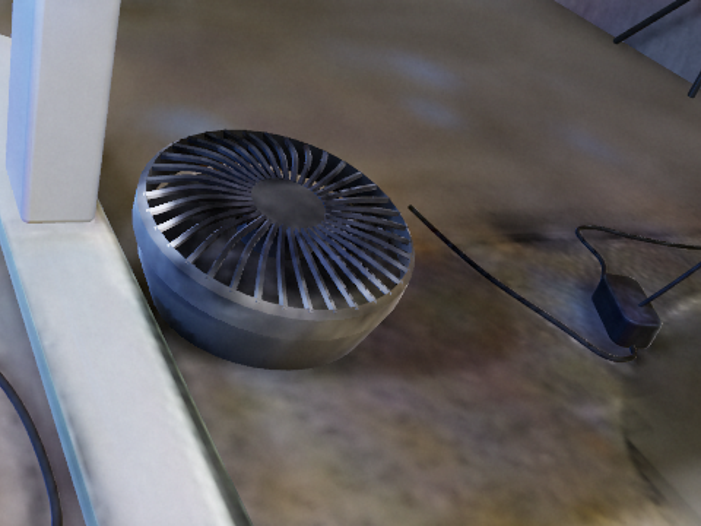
In camera coordinates, the floor fan @ (289, 295) has a depth of 525 millimeters.
To fit around the floor fan @ (289, 295), the fingers should spread 192 millimeters.
